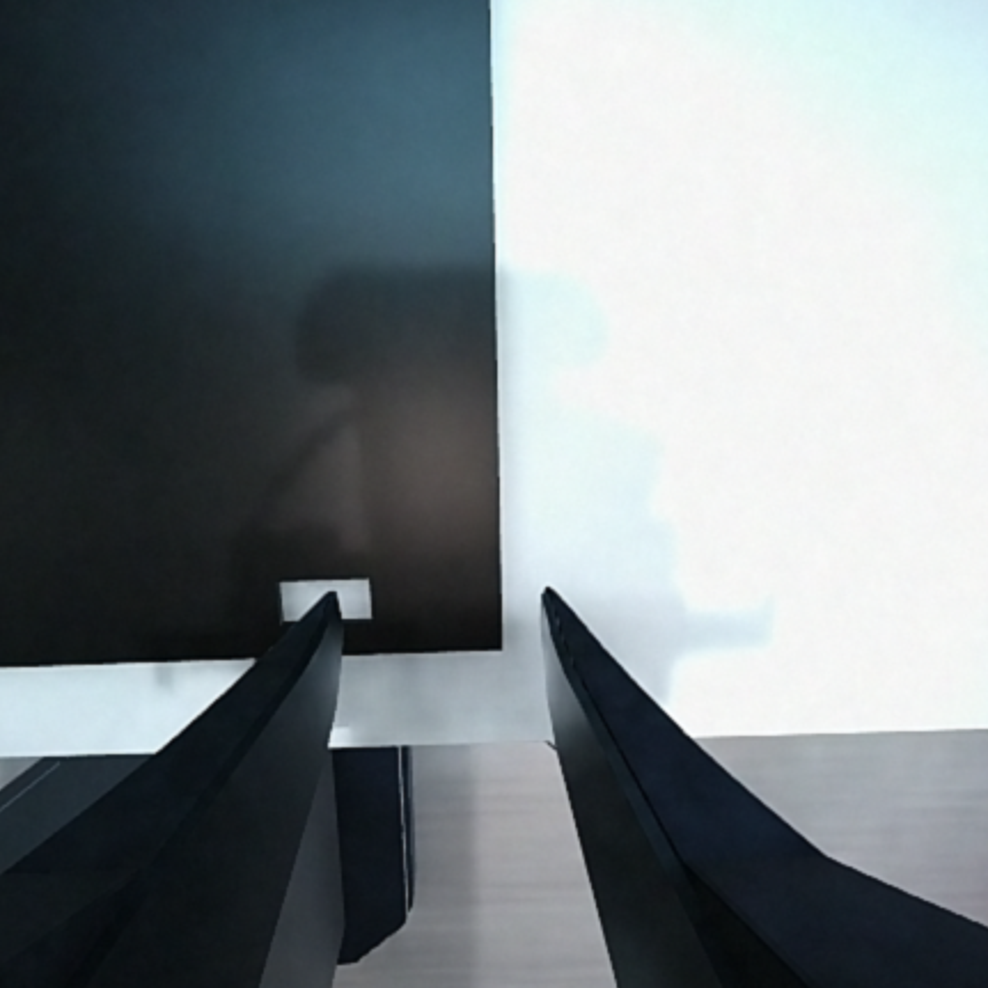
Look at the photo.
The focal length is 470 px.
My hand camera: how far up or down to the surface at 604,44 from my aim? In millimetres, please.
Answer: up 116
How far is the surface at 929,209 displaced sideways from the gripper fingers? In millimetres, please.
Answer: right 125
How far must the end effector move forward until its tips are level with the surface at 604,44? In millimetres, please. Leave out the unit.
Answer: 72
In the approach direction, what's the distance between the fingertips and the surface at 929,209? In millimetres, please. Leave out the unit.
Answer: 60
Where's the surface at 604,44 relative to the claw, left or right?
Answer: right
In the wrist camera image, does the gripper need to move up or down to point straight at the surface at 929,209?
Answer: up
